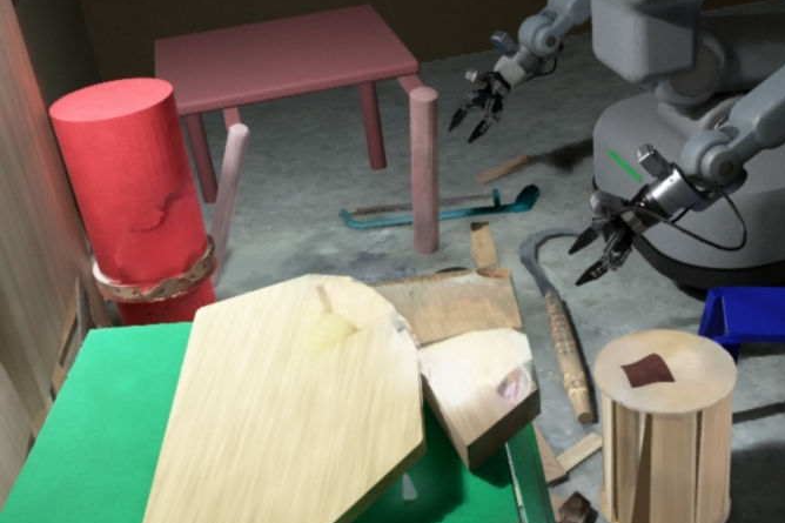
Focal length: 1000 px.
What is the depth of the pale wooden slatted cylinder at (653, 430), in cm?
140.5
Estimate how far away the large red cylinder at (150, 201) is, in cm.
165.8
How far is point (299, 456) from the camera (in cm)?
84.6
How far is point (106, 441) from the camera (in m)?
0.94
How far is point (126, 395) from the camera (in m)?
1.00
